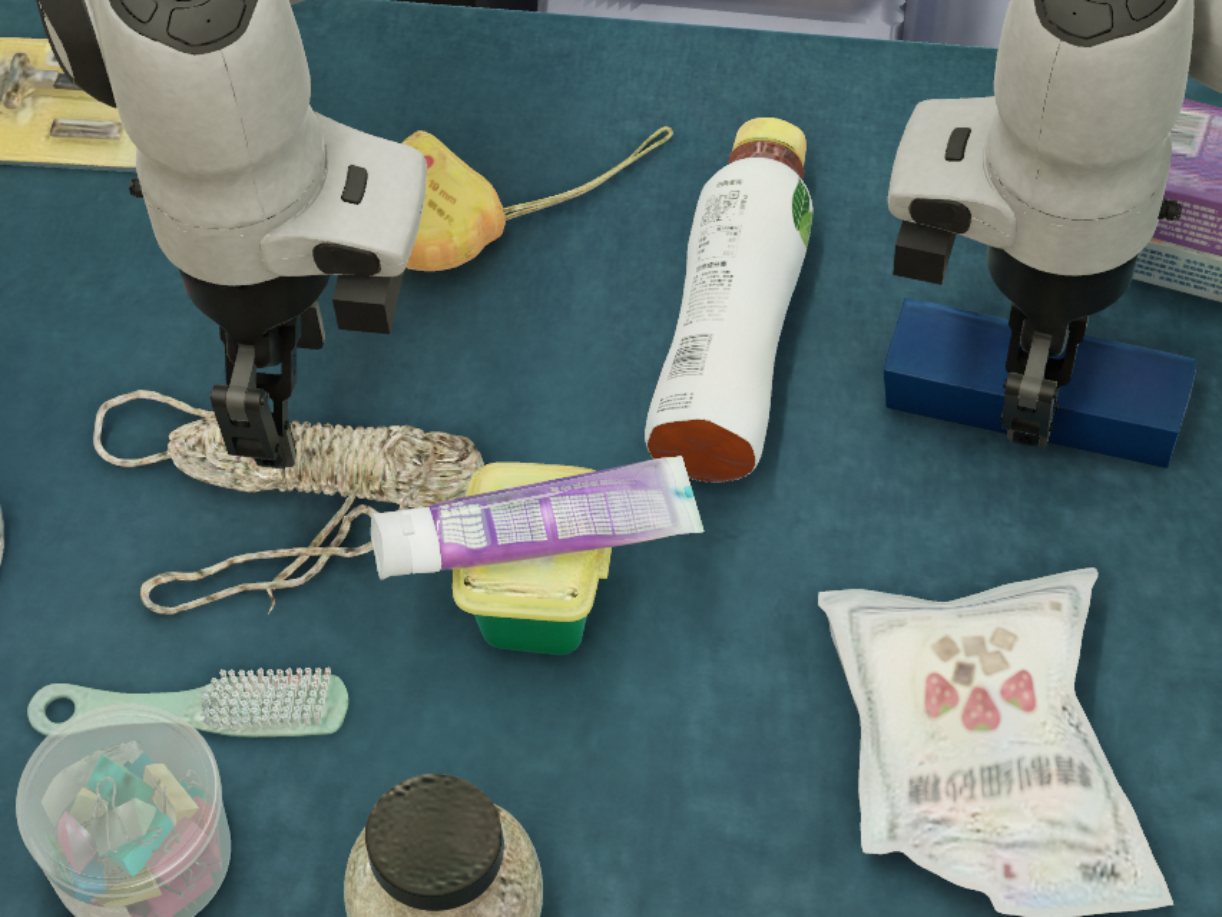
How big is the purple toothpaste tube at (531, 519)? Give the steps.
Physical span ~ 16.7 cm
Opposite edges: (372, 546), (693, 493)
Apparent span = sqrt((693 - 372)**2 + (546 - 493)**2) = 325 px
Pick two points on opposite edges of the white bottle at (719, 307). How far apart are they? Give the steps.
Physical span ~ 5.7 cm
Opposite edges: (682, 299), (783, 322)
Apparent span = sqrt((783 - 682)**2 + (322 - 299)**2) = 104 px
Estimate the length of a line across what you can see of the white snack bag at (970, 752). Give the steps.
Physical span ~ 11.7 cm
Opposite edges: (859, 773), (1092, 731)
Apparent span = sqrt((1092 - 859)**2 + (773 - 731)**2) = 237 px
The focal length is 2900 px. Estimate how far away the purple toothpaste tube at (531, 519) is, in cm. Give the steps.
Depth = focal length * physical span / apparent span = 2900 * 16.7 / 325 = 149.0 cm
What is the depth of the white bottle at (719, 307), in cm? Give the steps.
Depth = focal length * physical span / apparent span = 2900 * 5.7 / 104 = 158.9 cm
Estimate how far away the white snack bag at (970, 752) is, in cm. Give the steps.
Depth = focal length * physical span / apparent span = 2900 * 11.7 / 237 = 143.2 cm
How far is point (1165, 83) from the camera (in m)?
1.310
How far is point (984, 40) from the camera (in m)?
2.183
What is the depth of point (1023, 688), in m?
1.437
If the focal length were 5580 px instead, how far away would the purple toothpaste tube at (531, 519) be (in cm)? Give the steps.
Depth = focal length * physical span / apparent span = 5580 * 16.7 / 325 = 286.7 cm
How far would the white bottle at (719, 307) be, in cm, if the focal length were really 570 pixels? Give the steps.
Depth = focal length * physical span / apparent span = 570 * 5.7 / 104 = 31.2 cm
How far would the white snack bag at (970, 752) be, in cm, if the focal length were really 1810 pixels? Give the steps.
Depth = focal length * physical span / apparent span = 1810 * 11.7 / 237 = 89.4 cm
